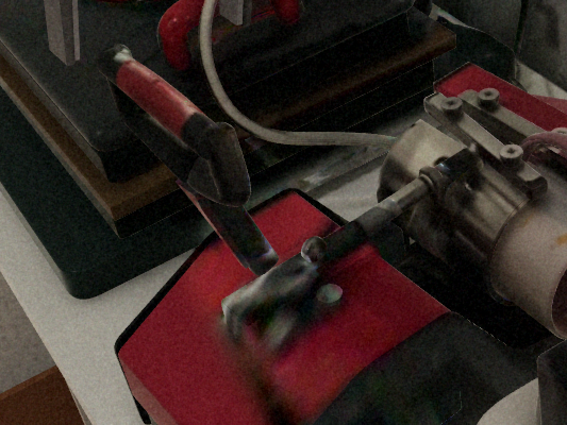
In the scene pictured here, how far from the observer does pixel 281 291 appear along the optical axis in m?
0.721

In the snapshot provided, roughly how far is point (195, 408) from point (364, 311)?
0.385 ft

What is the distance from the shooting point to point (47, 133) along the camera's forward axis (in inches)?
36.20

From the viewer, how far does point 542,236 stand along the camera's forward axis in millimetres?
724

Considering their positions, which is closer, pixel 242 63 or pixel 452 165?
pixel 452 165

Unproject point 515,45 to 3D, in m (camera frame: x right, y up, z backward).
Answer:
(0.214, 0.155, -1.107)

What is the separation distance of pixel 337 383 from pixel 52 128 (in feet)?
1.178

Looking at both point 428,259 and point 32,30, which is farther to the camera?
point 32,30

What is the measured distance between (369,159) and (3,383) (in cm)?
82.6

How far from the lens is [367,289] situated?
718mm

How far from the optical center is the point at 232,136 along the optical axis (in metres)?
0.570

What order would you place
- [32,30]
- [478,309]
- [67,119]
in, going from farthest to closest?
[32,30] > [67,119] > [478,309]

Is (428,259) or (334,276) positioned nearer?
(334,276)

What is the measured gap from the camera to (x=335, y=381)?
2.221ft

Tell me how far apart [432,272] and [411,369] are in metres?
0.164

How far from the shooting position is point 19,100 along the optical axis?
96.2 centimetres

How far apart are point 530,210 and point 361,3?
0.764ft

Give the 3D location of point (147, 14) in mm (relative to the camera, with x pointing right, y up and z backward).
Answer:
(-105, 153, -924)

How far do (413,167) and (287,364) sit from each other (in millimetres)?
175

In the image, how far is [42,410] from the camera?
1690mm

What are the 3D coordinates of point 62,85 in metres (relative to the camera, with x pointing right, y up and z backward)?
(-0.160, 0.092, -0.870)

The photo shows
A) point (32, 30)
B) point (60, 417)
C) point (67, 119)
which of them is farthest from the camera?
point (60, 417)

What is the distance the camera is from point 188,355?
2.434 ft
